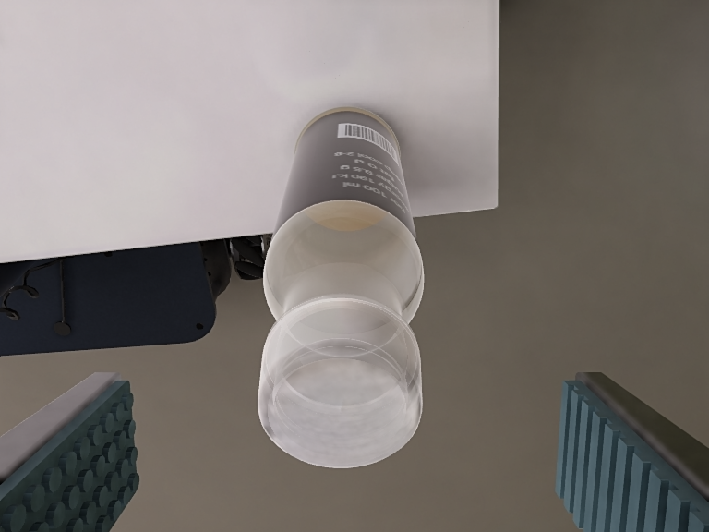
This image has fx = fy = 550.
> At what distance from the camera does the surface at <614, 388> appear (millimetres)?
Close to 93 mm.
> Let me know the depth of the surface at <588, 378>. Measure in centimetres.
Roughly 9.8 cm.
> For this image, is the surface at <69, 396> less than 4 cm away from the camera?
Nope
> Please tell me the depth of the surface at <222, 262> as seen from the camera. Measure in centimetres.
I'd estimate 103.5 cm.
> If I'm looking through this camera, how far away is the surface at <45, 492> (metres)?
0.073 m from the camera.
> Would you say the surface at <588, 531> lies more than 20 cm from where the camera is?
Nope
